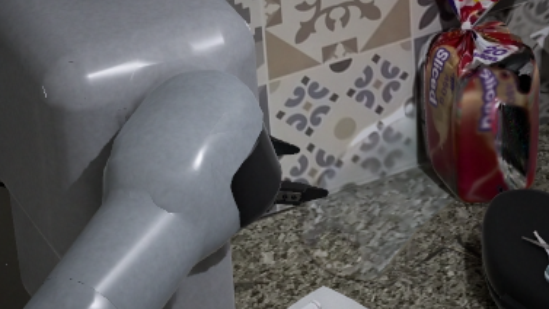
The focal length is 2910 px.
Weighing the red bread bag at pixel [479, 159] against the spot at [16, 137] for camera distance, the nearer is the spot at [16, 137].
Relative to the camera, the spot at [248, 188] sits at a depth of 237 cm.
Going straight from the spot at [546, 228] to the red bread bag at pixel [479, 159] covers 16 cm.
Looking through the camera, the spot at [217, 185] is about 232 cm away.
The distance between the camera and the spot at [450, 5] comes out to 326 cm.
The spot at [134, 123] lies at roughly 235 cm from the camera.
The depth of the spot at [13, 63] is 245 cm.
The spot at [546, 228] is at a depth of 312 cm.
